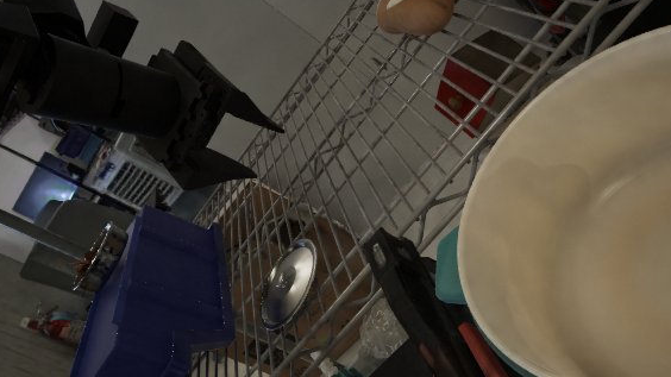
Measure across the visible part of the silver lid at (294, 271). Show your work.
Actual size ≈ 9.7 cm
Opposite edges: (266, 328), (310, 240)
Size in the image = sqrt((310 - 266)^2 + (328 - 240)^2) = 98 px
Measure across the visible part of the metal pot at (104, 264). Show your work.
Actual size ≈ 8.7 cm
Opposite edges: (85, 292), (118, 228)
Size in the image = sqrt((118 - 85)^2 + (292 - 228)^2) = 72 px
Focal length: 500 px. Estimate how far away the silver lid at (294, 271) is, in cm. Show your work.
Depth = focal length * actual size / size in the image = 500 * 9.7 / 98 = 49.5 cm
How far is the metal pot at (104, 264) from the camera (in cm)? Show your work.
Depth = focal length * actual size / size in the image = 500 * 8.7 / 72 = 60.4 cm
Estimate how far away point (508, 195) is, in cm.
21.5
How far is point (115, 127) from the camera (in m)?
0.38
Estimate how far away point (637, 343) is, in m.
0.18
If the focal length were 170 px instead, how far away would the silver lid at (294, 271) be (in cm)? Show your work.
Depth = focal length * actual size / size in the image = 170 * 9.7 / 98 = 16.8 cm
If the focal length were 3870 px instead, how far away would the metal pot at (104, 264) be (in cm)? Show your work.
Depth = focal length * actual size / size in the image = 3870 * 8.7 / 72 = 467.6 cm
